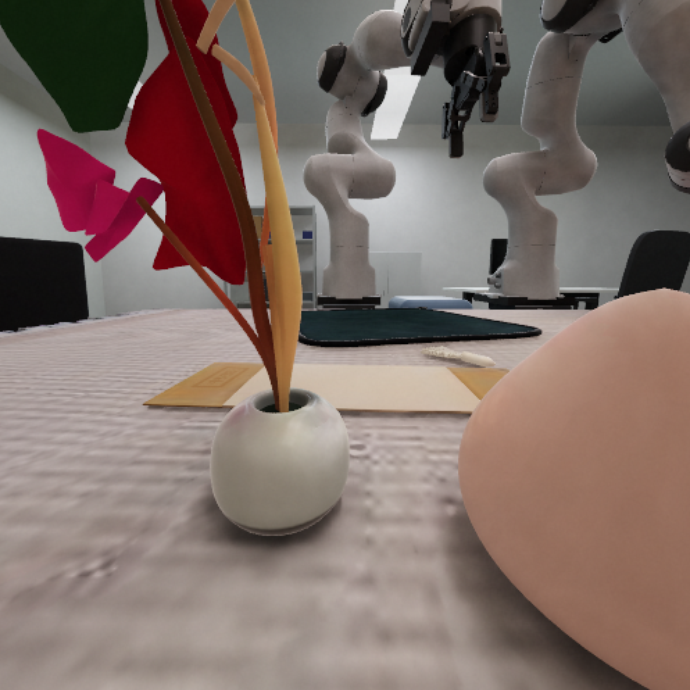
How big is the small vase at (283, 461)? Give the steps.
True size ≈ 3.6 cm
Edge pixels: (209, 461), (349, 461)
Size in the image = 349 - 209 = 140 px
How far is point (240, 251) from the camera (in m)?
0.08
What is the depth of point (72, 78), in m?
0.06
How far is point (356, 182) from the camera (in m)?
0.76
